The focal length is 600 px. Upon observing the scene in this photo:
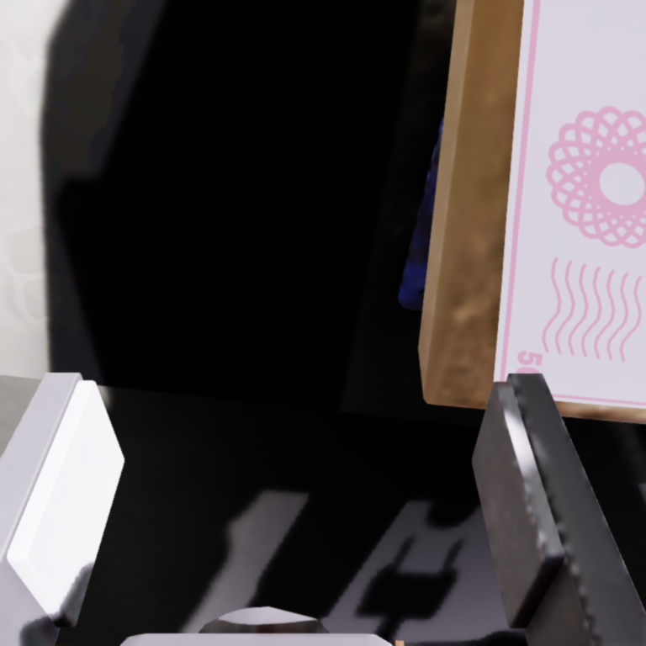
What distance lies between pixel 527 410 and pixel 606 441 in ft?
1.731

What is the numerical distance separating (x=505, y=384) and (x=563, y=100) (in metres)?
0.094

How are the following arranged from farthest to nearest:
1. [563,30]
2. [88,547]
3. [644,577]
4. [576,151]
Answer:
[644,577], [576,151], [563,30], [88,547]

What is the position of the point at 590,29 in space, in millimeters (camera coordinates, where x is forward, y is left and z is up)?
(152, -68, 75)

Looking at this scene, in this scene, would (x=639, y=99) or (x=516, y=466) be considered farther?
(x=639, y=99)

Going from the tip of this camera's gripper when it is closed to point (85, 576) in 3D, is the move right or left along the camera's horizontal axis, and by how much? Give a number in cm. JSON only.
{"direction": "left", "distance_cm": 3.9}

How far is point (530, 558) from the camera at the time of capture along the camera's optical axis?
0.095 metres

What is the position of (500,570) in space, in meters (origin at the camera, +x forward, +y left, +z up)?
(0.111, -0.033, -0.046)

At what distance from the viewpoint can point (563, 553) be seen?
0.089 metres

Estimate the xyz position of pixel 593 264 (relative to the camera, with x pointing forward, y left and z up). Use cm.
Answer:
(19.9, -9.0, 2.0)

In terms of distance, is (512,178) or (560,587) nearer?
(560,587)

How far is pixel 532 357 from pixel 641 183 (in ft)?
0.249

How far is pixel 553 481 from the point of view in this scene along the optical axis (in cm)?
9.8

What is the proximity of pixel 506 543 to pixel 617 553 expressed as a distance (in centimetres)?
2.3

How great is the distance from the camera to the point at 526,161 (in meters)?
0.176

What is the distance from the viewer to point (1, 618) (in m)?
0.088

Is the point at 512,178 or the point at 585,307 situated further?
the point at 585,307

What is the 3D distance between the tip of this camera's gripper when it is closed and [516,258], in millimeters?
110

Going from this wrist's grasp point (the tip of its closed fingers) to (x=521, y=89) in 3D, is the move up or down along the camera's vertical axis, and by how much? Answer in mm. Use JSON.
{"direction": "up", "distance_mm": 85}

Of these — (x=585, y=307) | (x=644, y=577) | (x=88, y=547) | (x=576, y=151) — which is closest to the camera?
(x=88, y=547)

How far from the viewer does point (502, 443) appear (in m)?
0.110

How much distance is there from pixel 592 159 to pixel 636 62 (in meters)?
0.028

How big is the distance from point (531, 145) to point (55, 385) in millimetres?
141

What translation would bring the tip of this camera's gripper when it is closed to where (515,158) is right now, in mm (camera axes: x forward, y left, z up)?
(51, -62, 69)

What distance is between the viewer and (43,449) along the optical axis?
10.2 cm

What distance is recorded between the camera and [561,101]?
0.539 feet

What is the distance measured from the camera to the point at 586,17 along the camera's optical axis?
150mm
